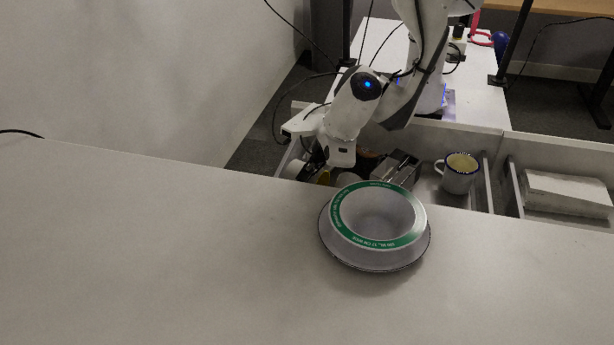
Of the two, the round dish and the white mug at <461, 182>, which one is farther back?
the white mug

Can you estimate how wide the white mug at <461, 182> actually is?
11.0 centimetres

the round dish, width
16.5 centimetres

